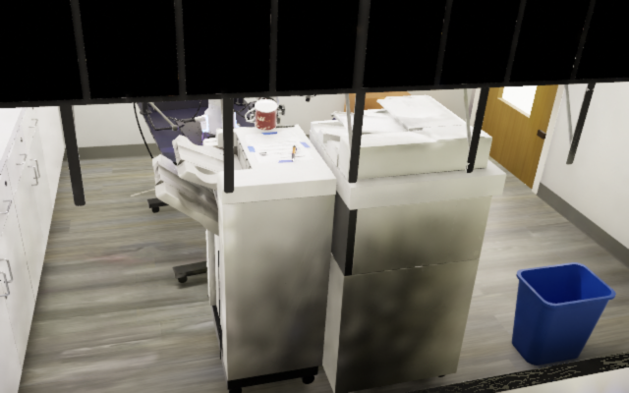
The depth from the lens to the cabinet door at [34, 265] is 2.9 m.
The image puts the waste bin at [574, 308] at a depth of 2.6 m.
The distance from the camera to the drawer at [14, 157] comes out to 2.6 m.
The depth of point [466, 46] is 1.8 m.
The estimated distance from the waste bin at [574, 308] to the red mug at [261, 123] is 1.6 m.
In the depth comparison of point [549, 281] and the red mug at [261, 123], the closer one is the red mug at [261, 123].
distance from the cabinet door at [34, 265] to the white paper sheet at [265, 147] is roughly 1.4 m
